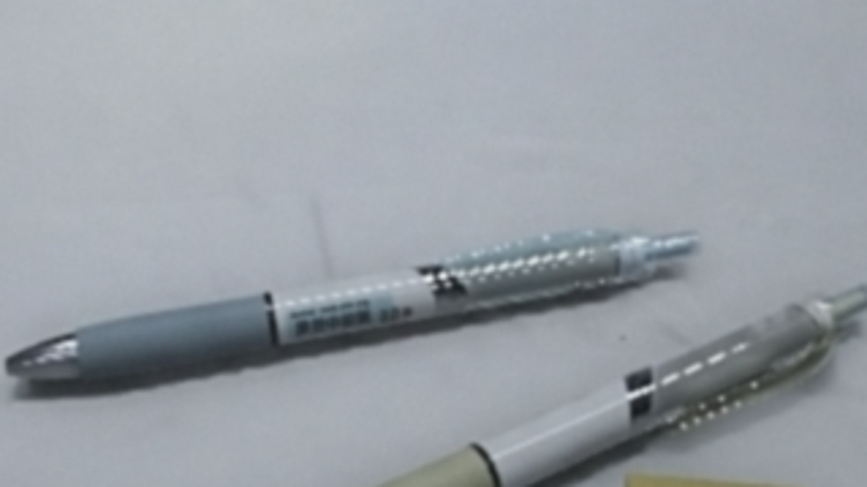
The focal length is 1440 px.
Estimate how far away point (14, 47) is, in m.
0.41
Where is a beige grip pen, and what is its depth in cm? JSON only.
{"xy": [612, 404], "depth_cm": 27.6}
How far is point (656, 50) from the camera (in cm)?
39.6
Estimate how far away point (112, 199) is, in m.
0.35
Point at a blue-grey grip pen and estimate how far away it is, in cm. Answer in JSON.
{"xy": [466, 276], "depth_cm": 30.7}
